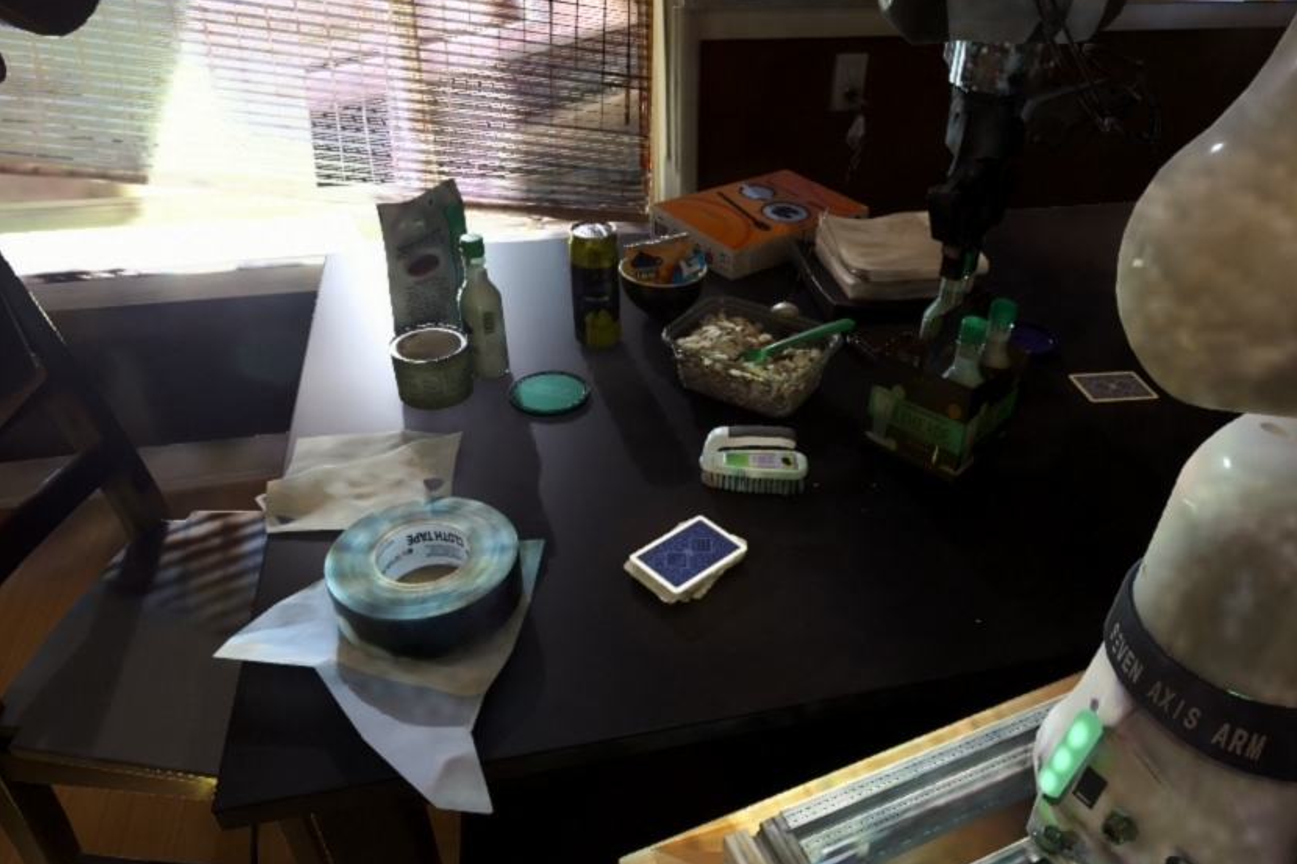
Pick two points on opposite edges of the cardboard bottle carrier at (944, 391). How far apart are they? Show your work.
True size ~ 15.5 cm
Edge pixels: (907, 332), (984, 456)
Apparent size = sqrt((984 - 907)**2 + (456 - 332)**2) = 146 px
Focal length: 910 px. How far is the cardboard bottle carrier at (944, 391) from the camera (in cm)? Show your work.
Depth = focal length * true size / apparent size = 910 * 15.5 / 146 = 96.6 cm
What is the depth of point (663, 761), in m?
1.008
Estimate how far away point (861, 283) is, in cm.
117.6
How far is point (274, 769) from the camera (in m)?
0.639
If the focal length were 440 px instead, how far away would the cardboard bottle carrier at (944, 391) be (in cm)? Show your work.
Depth = focal length * true size / apparent size = 440 * 15.5 / 146 = 46.7 cm
